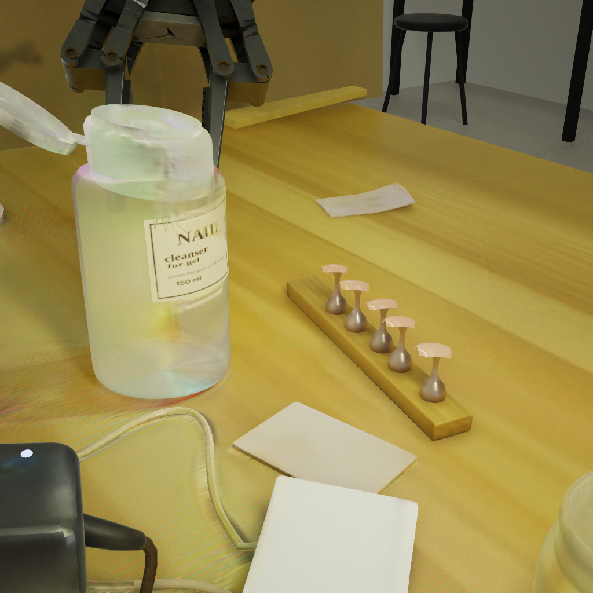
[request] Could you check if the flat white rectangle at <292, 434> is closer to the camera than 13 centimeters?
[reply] no
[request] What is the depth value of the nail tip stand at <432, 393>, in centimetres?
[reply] about 32.3 centimeters
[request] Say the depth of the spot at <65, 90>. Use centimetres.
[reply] about 67.5 centimeters
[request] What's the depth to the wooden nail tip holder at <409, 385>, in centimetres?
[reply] about 33.6 centimeters
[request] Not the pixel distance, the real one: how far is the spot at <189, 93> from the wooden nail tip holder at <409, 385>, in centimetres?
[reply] about 47.7 centimeters
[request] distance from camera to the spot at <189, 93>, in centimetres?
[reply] about 73.4 centimeters
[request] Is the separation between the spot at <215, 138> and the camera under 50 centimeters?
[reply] yes
